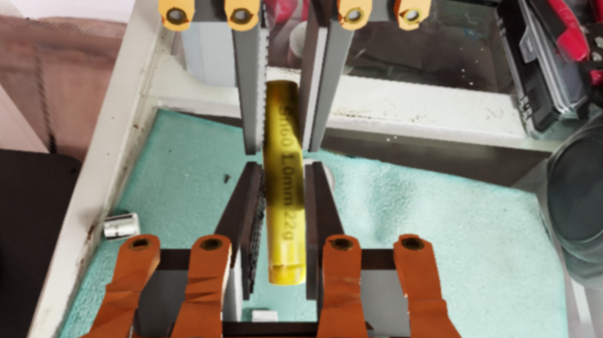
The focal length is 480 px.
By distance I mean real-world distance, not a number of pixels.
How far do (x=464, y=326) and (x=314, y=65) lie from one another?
0.782ft

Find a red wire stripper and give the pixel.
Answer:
(588, 71)

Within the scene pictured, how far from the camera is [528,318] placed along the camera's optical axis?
33.6cm

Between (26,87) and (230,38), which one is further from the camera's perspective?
(26,87)

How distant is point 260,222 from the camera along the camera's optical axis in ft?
0.577

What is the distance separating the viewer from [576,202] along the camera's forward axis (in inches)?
12.95

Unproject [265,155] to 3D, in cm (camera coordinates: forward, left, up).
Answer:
(20.4, 1.5, 0.6)

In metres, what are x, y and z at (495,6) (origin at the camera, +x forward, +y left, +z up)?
(0.473, -0.192, 0.162)

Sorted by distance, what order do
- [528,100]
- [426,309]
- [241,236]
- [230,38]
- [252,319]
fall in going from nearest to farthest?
1. [426,309]
2. [241,236]
3. [252,319]
4. [230,38]
5. [528,100]

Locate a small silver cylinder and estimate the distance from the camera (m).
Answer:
(128,228), 0.318 m

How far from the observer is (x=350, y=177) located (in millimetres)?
369

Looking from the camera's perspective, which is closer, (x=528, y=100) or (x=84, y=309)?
(x=84, y=309)

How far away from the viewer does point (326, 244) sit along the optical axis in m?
0.130

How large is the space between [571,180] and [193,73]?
0.297 metres

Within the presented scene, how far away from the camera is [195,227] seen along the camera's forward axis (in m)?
0.337

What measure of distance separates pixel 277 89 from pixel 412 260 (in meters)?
0.104

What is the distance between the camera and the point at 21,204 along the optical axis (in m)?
0.793

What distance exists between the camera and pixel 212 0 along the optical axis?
0.467ft

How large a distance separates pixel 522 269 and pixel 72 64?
0.604 m
